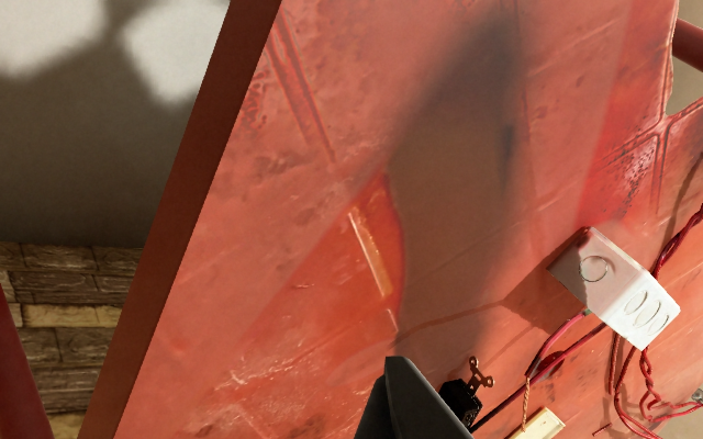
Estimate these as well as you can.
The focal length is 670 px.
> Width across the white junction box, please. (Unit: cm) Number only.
4.7
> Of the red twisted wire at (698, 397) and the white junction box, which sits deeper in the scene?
red twisted wire
